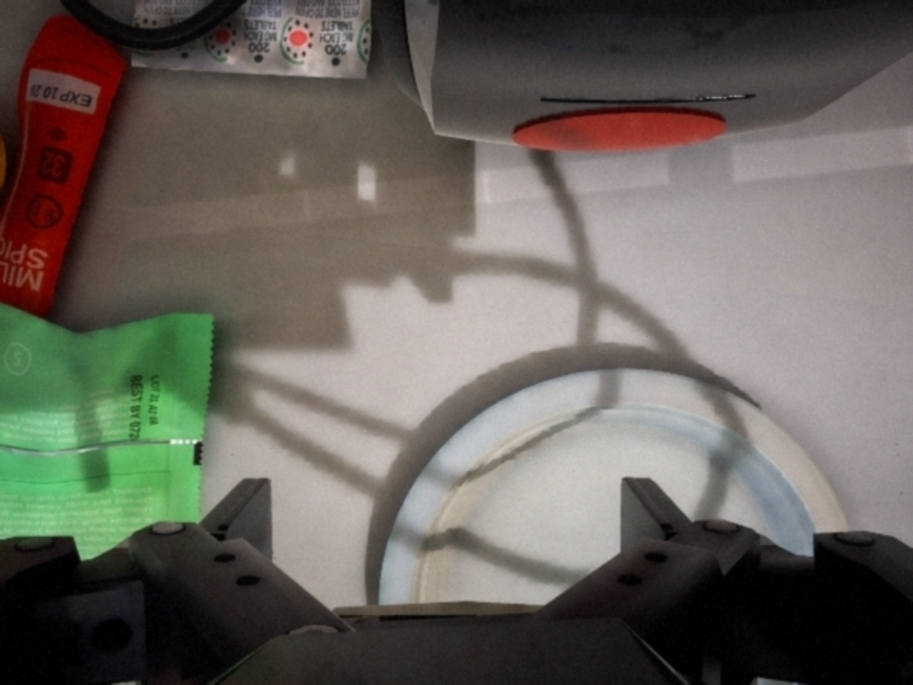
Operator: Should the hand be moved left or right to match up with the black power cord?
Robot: Left
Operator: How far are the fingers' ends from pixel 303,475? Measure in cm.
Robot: 10.6cm
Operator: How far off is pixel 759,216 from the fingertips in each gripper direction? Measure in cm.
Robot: 10.0cm right / 6.8cm up / 9.7cm forward
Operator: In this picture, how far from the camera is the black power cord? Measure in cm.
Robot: 26.0cm
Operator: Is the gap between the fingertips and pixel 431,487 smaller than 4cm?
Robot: Nope
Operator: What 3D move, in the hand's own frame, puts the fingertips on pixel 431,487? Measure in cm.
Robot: 0.6cm left / 1.6cm down / 7.7cm forward
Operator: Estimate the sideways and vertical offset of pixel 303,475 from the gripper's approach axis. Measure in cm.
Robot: 4.8cm left / 1.6cm down
